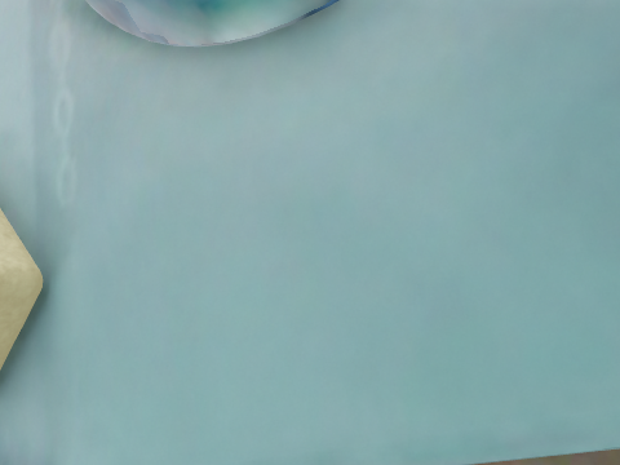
The z-distance from the camera to the surface at (20, 327) is 25.8 cm.
Straight-line distance, the surface at (300, 10) to the surface at (123, 5): 6.7 cm.
In this image, the depth of the surface at (158, 39) is roughly 22.8 cm.
The range offset of the surface at (123, 5) beyond the surface at (300, 10) is 3.5 cm.
The z-distance from the camera to the surface at (4, 293) is 24.3 cm.
